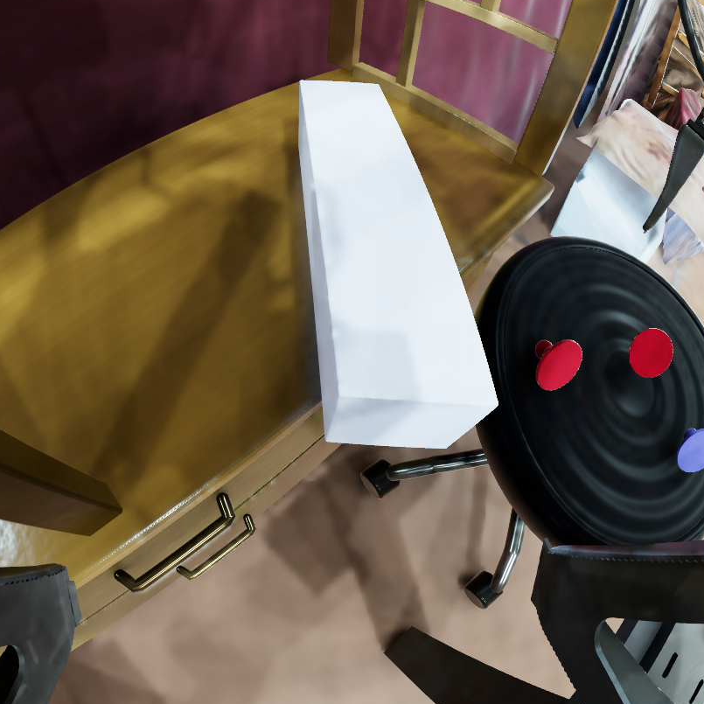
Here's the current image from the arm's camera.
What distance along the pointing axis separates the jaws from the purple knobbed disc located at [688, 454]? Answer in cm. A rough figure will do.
16

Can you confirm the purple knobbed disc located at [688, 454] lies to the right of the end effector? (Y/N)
Y

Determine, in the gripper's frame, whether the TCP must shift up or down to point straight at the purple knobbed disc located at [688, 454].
down

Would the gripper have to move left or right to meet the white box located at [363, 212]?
right

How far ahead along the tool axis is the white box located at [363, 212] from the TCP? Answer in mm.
116

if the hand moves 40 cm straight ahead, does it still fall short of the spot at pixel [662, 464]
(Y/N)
N

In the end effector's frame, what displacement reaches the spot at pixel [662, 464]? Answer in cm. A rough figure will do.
right by 30, down by 6, forward by 18

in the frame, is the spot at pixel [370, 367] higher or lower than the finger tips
higher

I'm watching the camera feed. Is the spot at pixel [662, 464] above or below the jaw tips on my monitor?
above

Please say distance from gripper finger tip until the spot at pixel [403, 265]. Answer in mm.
135

